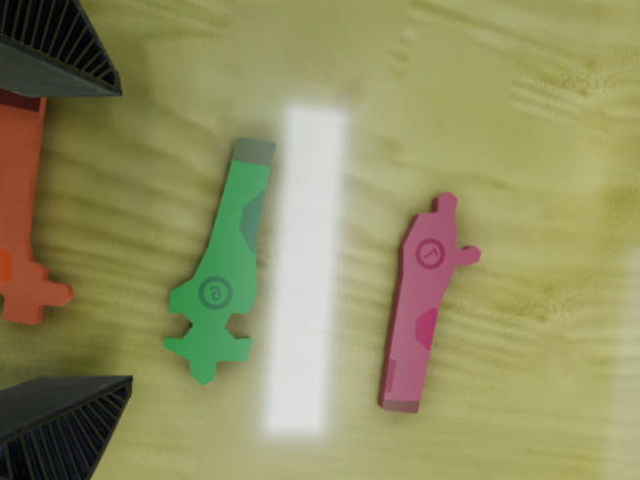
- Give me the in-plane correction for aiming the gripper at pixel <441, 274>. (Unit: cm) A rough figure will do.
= 10 right; 1 down
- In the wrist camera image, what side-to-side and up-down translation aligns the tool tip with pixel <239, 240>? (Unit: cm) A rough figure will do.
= 3 right; 0 up
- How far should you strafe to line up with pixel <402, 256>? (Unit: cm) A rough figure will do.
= 8 right
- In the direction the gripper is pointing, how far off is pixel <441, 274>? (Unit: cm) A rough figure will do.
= 6
